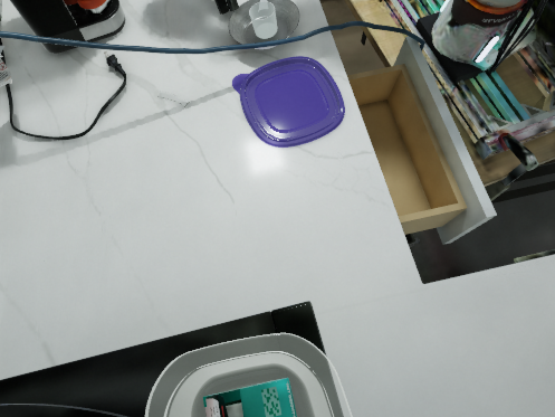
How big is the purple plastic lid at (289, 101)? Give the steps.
Actual span ≈ 17.1 cm
Opposite edges: (246, 118), (336, 84)
Apparent span = √((336 − 246)² + (118 − 84)²) = 96 px
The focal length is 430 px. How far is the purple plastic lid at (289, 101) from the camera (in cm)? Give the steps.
Depth = focal length × actual span ÷ apparent span = 430 × 17.1 ÷ 96 = 76.6 cm
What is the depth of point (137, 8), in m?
0.865
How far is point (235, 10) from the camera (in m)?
0.818
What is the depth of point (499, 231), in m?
1.566
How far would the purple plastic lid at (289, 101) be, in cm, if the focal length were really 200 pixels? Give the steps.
Depth = focal length × actual span ÷ apparent span = 200 × 17.1 ÷ 96 = 35.6 cm
